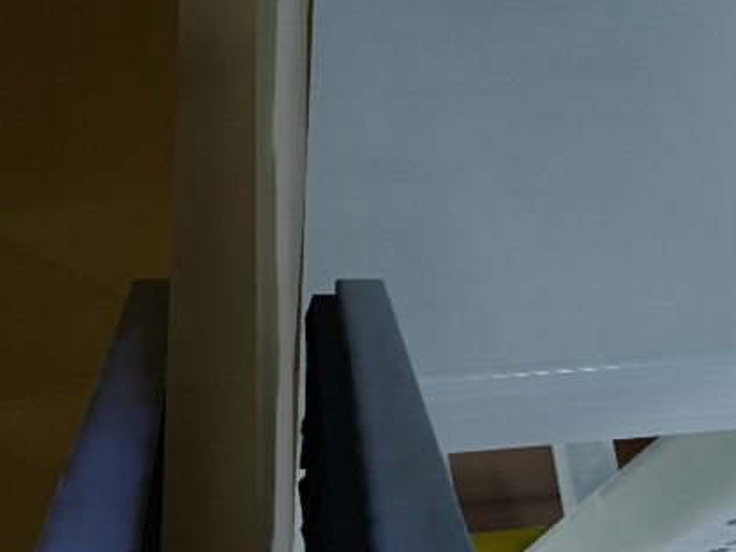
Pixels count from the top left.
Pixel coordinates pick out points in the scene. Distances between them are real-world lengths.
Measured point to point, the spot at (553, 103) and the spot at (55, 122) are 113 millimeters apart.
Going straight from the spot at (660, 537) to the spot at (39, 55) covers 315 millimeters.
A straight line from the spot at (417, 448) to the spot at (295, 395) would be 91 millimeters long.
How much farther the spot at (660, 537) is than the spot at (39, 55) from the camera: 238 millimeters.
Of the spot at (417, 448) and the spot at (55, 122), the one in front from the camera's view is the spot at (417, 448).
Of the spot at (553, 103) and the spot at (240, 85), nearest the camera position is the spot at (240, 85).
